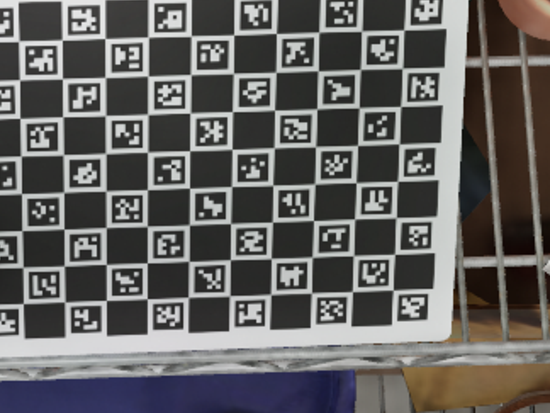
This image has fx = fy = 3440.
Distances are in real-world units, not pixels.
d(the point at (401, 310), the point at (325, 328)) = 0.04 meters.
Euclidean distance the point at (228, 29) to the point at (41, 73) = 0.09 meters.
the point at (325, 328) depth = 1.69 meters.
